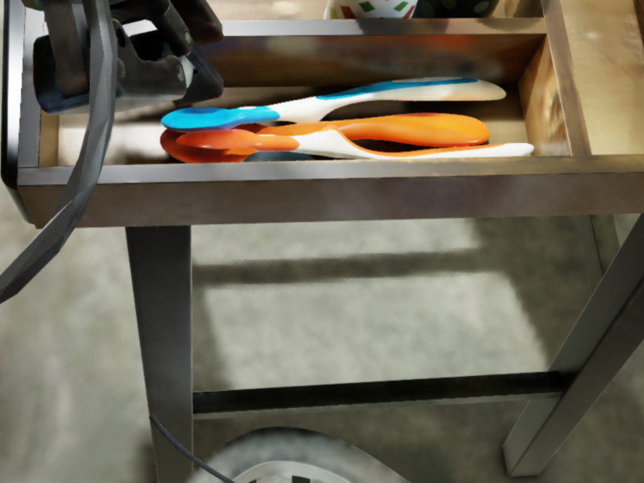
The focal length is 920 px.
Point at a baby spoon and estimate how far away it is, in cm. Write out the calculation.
Position in the image: (456, 91)
Edges: (162, 124), (493, 84)
Span in the image = √((493 - 162)² + (124 - 84)²) = 333 px
Actual span ≈ 15.7 cm
Distance from the camera = focal length × actual span / span in the image = 920 × 15.7 / 333 = 43.4 cm
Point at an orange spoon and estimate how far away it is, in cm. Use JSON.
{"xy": [328, 138], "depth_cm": 40.9}
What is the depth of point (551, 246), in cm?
115.5
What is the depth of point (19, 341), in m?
1.092
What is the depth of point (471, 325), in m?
1.114
